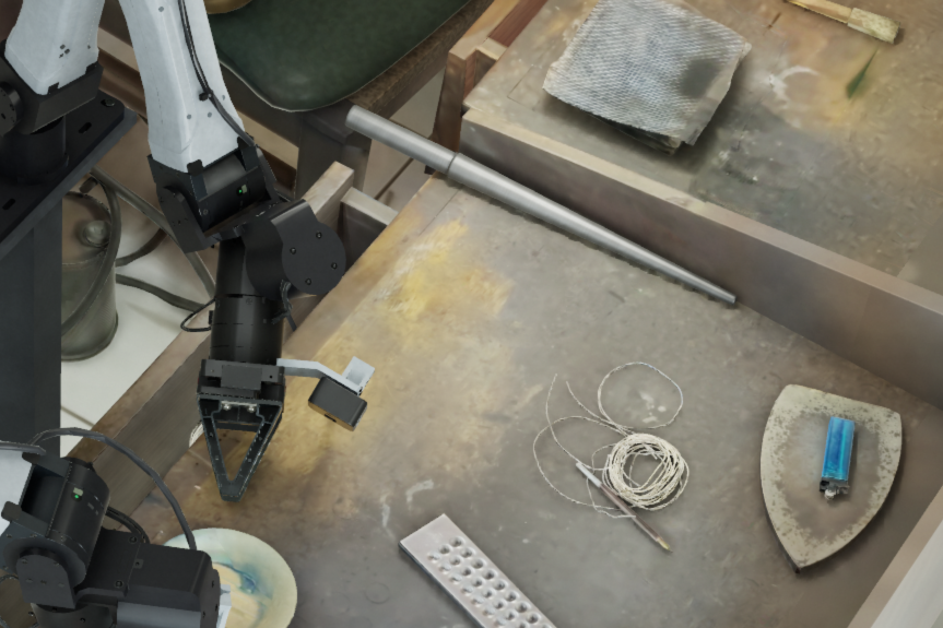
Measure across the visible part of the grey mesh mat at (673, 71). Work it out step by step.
Actual span ≈ 14.5 cm
Opposite edges: (577, 32), (726, 93)
Apparent span = √((726 - 577)² + (93 - 32)²) = 161 px
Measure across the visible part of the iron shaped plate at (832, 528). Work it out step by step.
Actual span ≈ 10.7 cm
Opposite edges: (758, 468), (885, 502)
Apparent span = √((885 - 758)² + (502 - 468)²) = 131 px
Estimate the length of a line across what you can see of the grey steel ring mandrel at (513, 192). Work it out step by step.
Actual span ≈ 37.6 cm
Opposite edges: (347, 115), (737, 296)
Apparent span = √((737 - 347)² + (296 - 115)²) = 430 px
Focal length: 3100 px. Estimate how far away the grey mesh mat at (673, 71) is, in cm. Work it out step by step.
Distance from the camera = focal length · actual span / apparent span = 3100 · 14.5 / 161 = 279.2 cm
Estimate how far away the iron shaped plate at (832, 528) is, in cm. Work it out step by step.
Distance from the camera = focal length · actual span / apparent span = 3100 · 10.7 / 131 = 253.2 cm
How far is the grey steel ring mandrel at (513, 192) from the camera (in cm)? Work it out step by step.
Distance from the camera = focal length · actual span / apparent span = 3100 · 37.6 / 430 = 271.1 cm
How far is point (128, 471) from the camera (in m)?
2.60
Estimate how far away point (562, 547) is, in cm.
248.4
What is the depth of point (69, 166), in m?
2.65
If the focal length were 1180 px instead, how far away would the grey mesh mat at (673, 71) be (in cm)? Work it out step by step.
Distance from the camera = focal length · actual span / apparent span = 1180 · 14.5 / 161 = 106.3 cm
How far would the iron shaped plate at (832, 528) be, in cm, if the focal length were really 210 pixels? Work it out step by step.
Distance from the camera = focal length · actual span / apparent span = 210 · 10.7 / 131 = 17.2 cm
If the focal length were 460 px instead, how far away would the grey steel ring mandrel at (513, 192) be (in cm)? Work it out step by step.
Distance from the camera = focal length · actual span / apparent span = 460 · 37.6 / 430 = 40.2 cm
